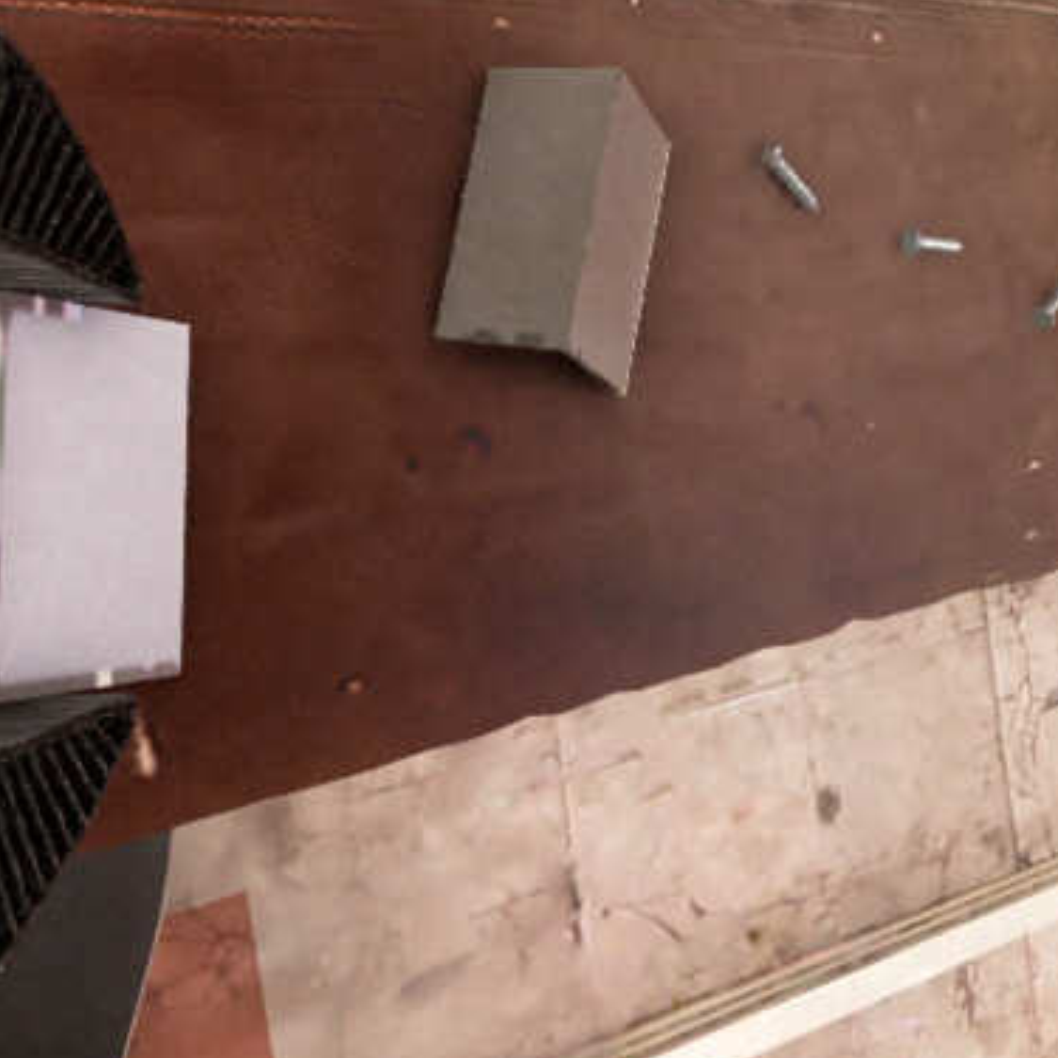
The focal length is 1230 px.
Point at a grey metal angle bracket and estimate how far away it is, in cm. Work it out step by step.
Pixel: (585, 193)
Endpoints: (533, 346), (589, 67)
Size in pixels = √((589 - 533)² + (346 - 67)²) = 285 px
True size ≈ 5.8 cm
Depth = focal length × true size / size in pixels = 1230 × 5.8 / 285 = 25.0 cm
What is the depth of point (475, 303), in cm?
24.3
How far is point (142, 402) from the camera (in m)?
0.20
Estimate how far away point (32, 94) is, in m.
0.16
